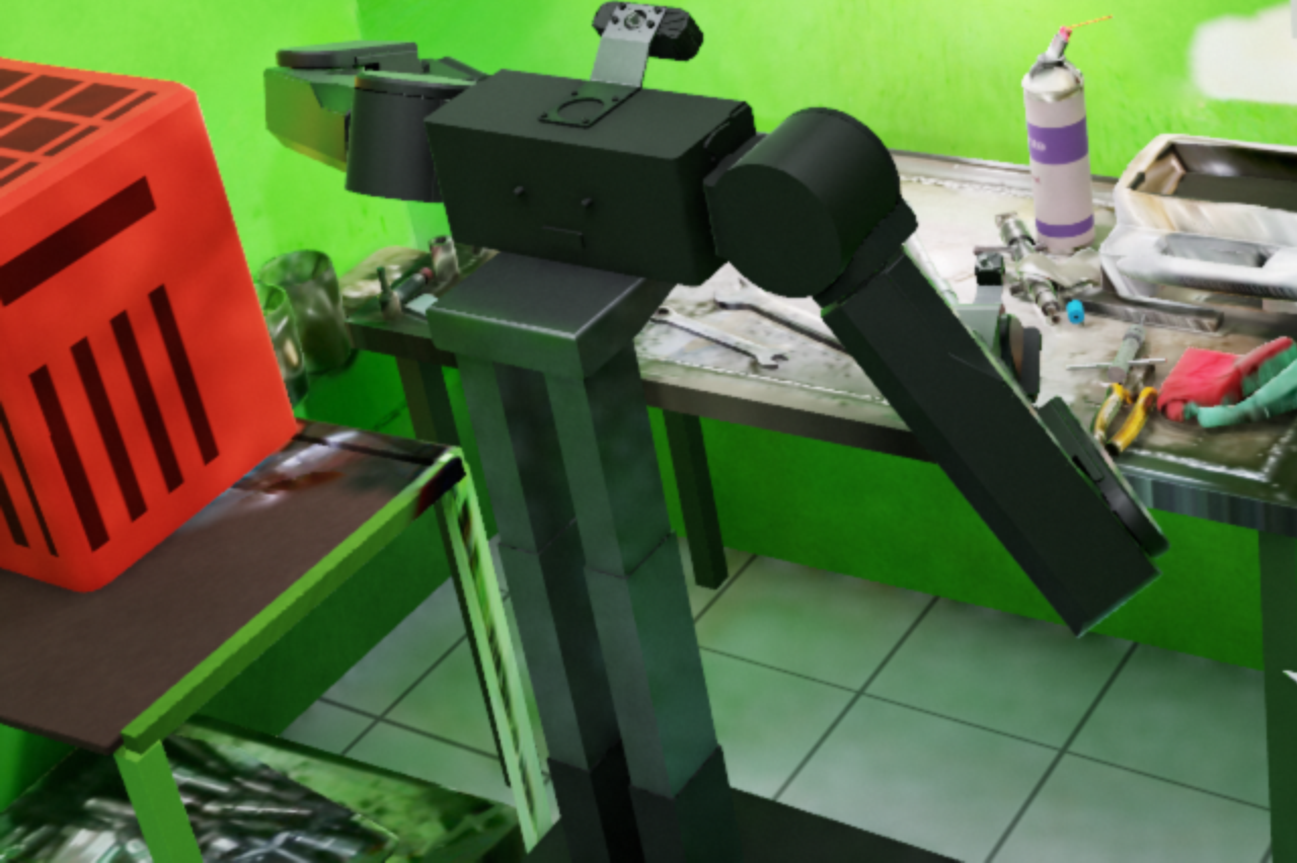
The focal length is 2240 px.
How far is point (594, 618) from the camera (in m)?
1.936
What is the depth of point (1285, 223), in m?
2.290
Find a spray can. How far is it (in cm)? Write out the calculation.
Location: (1058, 152)
Edges: (1050, 253), (1068, 26)
Size in pixels = sqrt((1068 - 1050)^2 + (253 - 26)^2) = 228 px
True size ≈ 26.0 cm
Depth = focal length * true size / size in pixels = 2240 * 26.0 / 228 = 255.4 cm
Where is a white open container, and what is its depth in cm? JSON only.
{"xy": [1188, 201], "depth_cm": 233.9}
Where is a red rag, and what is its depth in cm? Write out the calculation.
Location: (1237, 375)
Edges: (1159, 393), (1296, 346)
Size in pixels = sqrt((1296 - 1159)^2 + (393 - 346)^2) = 145 px
True size ≈ 14.9 cm
Depth = focal length * true size / size in pixels = 2240 * 14.9 / 145 = 230.2 cm
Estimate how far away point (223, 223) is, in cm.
220.5
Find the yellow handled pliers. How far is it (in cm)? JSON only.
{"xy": [1141, 402], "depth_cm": 217.8}
